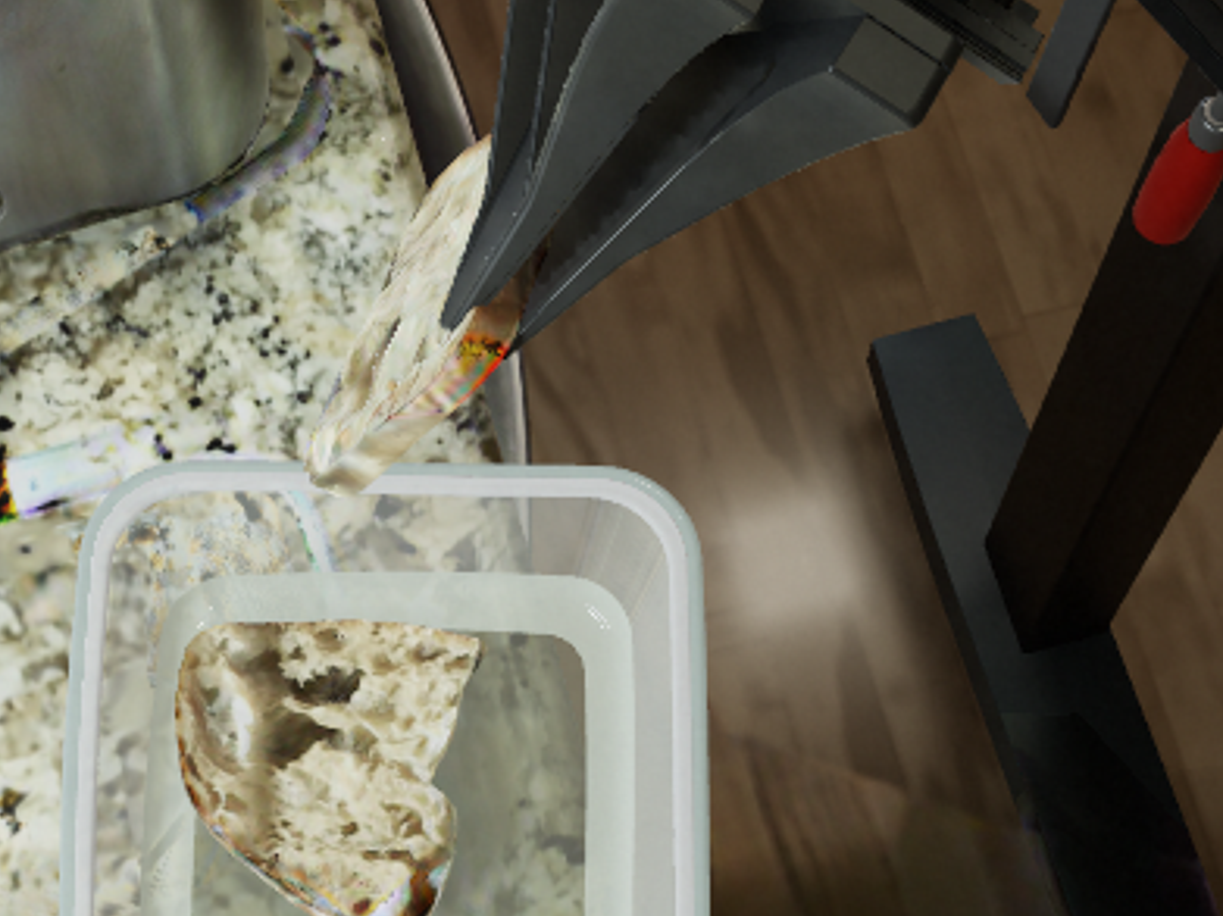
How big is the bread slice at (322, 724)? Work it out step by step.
True size ≈ 8.0 cm
Edges: (294, 906), (339, 619)
Size in pixels = sqrt((339 - 294)^2 + (906 - 619)^2) = 291 px
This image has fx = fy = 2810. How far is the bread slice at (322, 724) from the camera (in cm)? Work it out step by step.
Distance from the camera = focal length * true size / size in pixels = 2810 * 8.0 / 291 = 77.3 cm
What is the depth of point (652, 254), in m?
1.86
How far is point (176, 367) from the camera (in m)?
0.82
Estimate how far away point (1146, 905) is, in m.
1.62
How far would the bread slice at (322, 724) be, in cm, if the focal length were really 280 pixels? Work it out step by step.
Distance from the camera = focal length * true size / size in pixels = 280 * 8.0 / 291 = 7.7 cm
